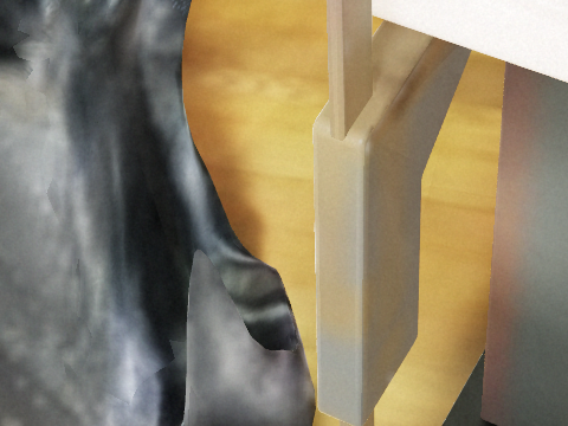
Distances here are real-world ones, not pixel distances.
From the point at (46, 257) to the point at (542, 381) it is 31.1 centimeters.
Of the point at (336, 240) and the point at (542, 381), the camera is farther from the point at (542, 381).
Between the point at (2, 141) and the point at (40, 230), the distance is 7.0 centimeters.
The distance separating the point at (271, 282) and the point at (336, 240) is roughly 74.2 centimeters.
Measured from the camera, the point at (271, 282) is 127.6 centimeters away.
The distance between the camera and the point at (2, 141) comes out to 109.5 centimeters.
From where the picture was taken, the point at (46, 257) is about 115.3 centimeters away.
